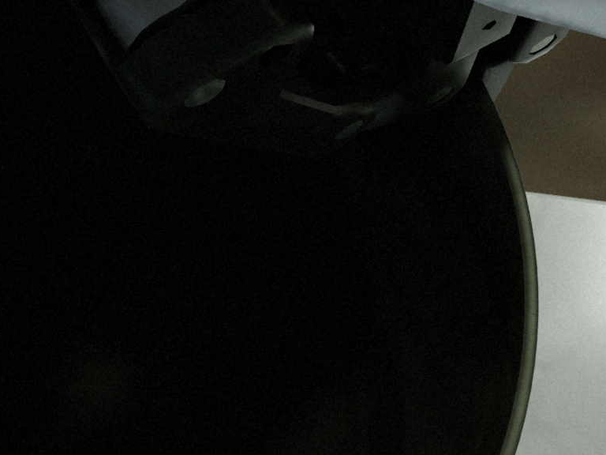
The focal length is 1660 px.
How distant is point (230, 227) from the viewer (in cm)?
38.5

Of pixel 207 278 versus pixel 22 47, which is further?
pixel 207 278

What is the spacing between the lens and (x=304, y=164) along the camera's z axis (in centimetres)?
36.2

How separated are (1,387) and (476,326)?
129 millimetres

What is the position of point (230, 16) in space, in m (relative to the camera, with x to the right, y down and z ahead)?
(-0.009, -0.026, 0.202)

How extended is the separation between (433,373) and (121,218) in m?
0.095

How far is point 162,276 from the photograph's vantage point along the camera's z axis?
38.1 centimetres

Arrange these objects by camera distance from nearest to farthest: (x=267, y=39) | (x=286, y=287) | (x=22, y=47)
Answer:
(x=267, y=39), (x=22, y=47), (x=286, y=287)

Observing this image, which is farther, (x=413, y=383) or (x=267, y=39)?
(x=413, y=383)

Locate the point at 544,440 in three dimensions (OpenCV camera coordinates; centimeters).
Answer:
(6.0, 5.3, 41.3)

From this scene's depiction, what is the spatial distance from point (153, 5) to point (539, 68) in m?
1.281

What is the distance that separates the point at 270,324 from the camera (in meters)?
0.378

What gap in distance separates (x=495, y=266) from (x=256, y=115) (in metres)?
0.069

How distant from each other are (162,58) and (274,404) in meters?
0.181

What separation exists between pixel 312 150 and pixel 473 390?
2.38 inches

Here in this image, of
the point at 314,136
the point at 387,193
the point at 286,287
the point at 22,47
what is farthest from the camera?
the point at 286,287

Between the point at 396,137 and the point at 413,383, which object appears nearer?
the point at 396,137

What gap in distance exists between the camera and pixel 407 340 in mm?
349

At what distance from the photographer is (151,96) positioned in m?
0.203

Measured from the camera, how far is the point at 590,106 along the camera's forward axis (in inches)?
57.02

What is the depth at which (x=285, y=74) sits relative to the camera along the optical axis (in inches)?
8.45

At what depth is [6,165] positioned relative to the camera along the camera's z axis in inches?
15.23

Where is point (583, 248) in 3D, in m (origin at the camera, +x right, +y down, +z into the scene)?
(0.073, 0.005, 0.431)
